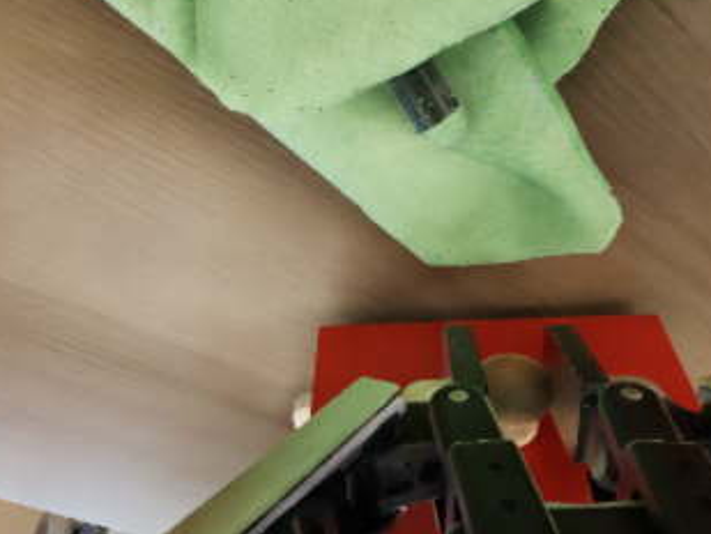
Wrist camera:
depth of the spot at (279, 208)
The spot at (279, 208) has a depth from the camera of 188 millimeters.
Can you tell how far the spot at (245, 281) is from the camera?
The camera is separated from the spot at (245, 281) by 207 millimeters.
Depth of the spot at (601, 440) from the viewer?
The camera sees the spot at (601, 440) at a depth of 121 millimeters.
how far is it the spot at (700, 300) to the spot at (17, 219)
Straight-line distance, the spot at (700, 300) to the spot at (17, 219): 227 millimeters.
Is the spot at (429, 171) more remote from the camera than the spot at (83, 229)?
no
What is the depth value of the spot at (700, 300)?
Measured from the camera, the spot at (700, 300) is 206 millimeters away.
